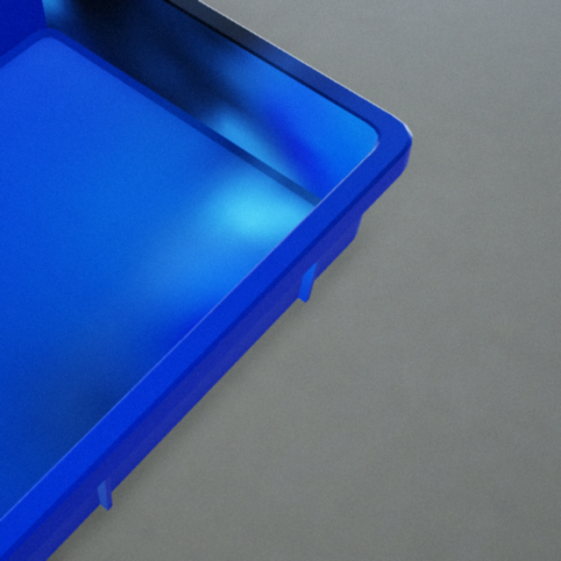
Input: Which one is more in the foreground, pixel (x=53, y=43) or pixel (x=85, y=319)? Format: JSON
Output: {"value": "pixel (x=85, y=319)"}
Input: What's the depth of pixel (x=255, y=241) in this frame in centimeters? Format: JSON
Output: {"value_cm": 45.7}
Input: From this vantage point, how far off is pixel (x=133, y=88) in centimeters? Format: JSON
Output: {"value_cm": 50.5}
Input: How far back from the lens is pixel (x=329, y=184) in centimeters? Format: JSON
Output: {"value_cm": 45.7}
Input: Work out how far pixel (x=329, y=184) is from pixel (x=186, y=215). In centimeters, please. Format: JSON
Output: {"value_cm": 6.5}
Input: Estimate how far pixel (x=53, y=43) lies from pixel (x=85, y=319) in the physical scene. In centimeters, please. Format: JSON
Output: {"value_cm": 16.3}
